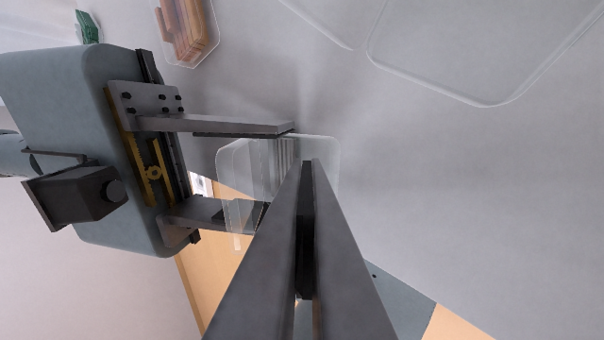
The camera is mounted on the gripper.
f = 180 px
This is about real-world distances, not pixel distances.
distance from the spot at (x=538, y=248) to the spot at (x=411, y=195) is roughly 45 mm
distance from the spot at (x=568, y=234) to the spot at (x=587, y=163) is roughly 26 mm
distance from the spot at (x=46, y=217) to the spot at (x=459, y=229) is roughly 192 mm
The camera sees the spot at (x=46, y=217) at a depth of 83 mm.
